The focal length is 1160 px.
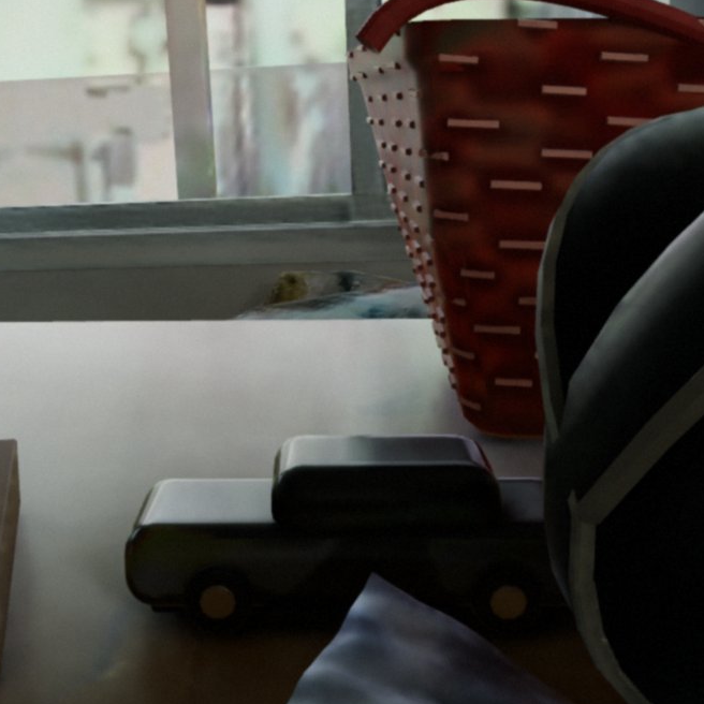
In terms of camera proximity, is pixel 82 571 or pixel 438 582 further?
pixel 82 571

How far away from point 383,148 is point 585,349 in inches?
9.78

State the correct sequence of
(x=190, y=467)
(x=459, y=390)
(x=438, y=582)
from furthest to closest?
(x=459, y=390), (x=190, y=467), (x=438, y=582)

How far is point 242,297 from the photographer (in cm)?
174.0

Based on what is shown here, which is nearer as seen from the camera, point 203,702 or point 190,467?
point 203,702

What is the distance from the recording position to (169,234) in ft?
5.631

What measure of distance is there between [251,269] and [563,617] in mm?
1564

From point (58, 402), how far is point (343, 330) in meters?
0.135

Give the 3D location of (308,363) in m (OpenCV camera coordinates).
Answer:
(-0.014, 0.004, 0.368)

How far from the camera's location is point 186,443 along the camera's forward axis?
279 mm

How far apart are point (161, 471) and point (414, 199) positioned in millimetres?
93

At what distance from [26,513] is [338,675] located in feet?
0.422

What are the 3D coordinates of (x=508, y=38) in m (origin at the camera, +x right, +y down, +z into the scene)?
(0.032, -0.064, 0.238)

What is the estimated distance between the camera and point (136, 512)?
0.231 metres

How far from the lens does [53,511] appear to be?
0.231 metres

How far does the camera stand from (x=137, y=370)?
0.357 metres

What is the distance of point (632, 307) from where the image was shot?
97 mm

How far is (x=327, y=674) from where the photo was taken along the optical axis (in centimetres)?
11.7

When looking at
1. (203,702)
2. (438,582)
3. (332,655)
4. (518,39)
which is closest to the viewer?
(332,655)

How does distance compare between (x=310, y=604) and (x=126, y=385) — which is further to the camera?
(x=126, y=385)

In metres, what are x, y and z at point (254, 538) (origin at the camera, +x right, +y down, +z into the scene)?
(-0.015, 0.028, 0.177)

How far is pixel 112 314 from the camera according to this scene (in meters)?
1.764

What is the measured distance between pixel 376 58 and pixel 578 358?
205mm
